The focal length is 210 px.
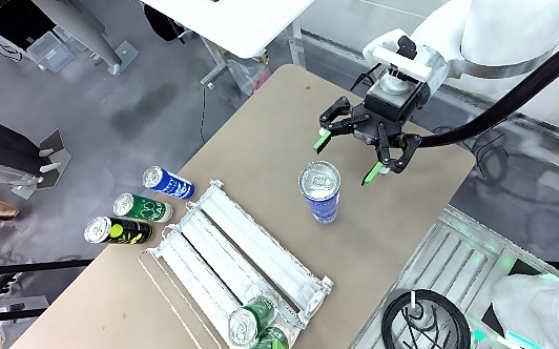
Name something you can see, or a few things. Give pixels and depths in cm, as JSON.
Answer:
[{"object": "white can rack", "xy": [205, 233], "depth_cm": 54.5}, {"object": "blue water can", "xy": [313, 180], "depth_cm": 26.4}, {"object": "green can", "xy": [160, 211], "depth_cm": 55.0}, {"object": "black can", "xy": [128, 229], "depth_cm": 51.6}]

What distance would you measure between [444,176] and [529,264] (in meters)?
0.29

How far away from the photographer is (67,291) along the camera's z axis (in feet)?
1.94

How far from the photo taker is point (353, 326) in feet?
1.39

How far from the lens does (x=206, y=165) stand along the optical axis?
62.3cm

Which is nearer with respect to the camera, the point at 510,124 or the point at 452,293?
the point at 452,293

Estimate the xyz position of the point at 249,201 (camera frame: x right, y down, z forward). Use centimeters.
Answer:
(-7.8, 6.7, 55.6)

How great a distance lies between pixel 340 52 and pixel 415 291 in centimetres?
185.8

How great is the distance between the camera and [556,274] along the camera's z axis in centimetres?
47.5

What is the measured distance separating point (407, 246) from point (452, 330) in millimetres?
246

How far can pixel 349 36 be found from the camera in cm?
162.6

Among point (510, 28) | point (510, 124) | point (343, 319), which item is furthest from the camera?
point (510, 124)

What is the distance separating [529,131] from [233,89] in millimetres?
2127

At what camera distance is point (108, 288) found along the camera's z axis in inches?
22.35

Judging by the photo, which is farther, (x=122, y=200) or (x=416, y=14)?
(x=416, y=14)

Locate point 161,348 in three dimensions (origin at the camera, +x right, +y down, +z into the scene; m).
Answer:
(-0.262, 0.384, 0.491)

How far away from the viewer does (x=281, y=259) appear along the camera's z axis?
1.586ft

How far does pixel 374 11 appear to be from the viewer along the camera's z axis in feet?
4.40
